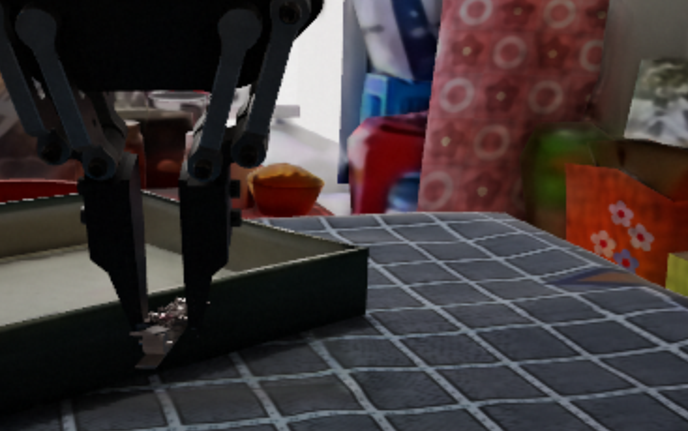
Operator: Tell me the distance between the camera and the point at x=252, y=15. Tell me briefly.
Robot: 265 mm from the camera.
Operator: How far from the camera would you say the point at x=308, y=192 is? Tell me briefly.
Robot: Looks like 1304 mm.
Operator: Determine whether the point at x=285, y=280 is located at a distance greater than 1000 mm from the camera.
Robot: nope
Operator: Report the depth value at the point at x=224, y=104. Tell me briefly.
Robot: 278 mm from the camera.
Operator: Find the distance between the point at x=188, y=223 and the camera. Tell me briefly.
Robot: 307 mm or so.
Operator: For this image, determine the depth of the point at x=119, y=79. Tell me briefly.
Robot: Around 280 mm.
